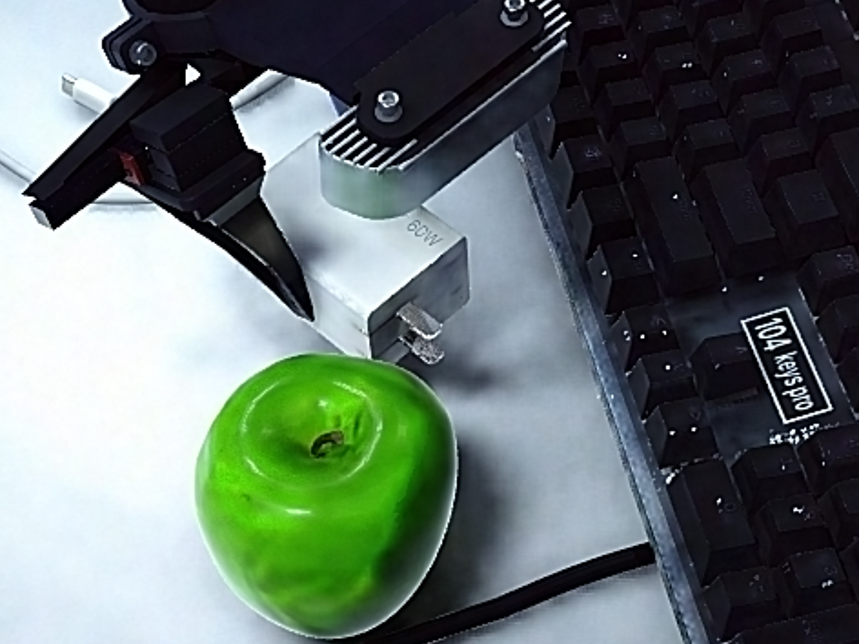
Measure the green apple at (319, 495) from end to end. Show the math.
Real size ≈ 8.1 cm
Endpoints: (277, 623), (366, 358)
Apparent size = √((366 − 277)² + (623 − 358)²) = 280 px
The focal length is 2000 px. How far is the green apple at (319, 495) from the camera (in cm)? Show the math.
Depth = focal length × real size ÷ apparent size = 2000 × 8.1 ÷ 280 = 57.9 cm
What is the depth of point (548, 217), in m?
0.649
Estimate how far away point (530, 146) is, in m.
0.668
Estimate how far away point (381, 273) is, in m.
0.608
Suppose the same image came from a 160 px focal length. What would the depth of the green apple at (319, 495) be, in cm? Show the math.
Depth = focal length × real size ÷ apparent size = 160 × 8.1 ÷ 280 = 4.6 cm
